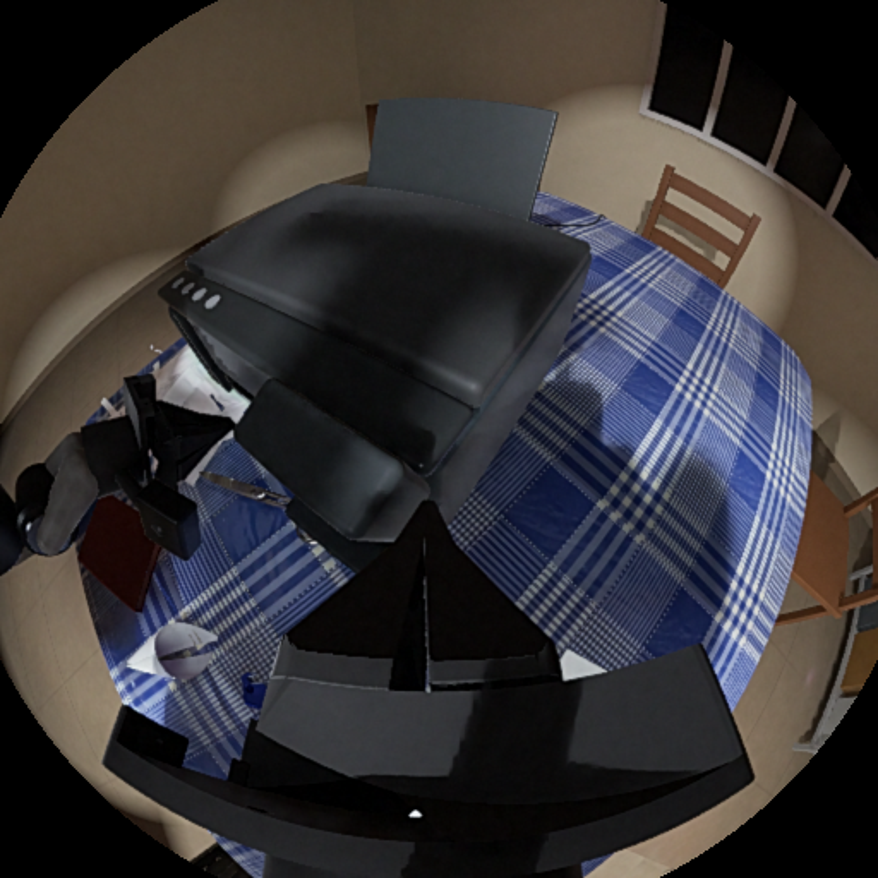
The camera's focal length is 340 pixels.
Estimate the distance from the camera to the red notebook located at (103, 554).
Roughly 9.6 in from the viewpoint.
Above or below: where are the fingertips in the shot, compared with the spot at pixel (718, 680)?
In the shot, the fingertips are above the spot at pixel (718, 680).
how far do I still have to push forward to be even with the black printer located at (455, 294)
4.5 in along the approach axis.
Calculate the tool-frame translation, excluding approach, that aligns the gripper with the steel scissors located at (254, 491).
It's 7.0 in left and 4.4 in down.
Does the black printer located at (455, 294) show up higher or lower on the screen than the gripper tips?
The black printer located at (455, 294) is higher in the image.
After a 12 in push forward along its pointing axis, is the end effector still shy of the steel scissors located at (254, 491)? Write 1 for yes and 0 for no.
0
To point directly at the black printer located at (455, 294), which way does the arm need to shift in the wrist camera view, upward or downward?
Camera frame says up.
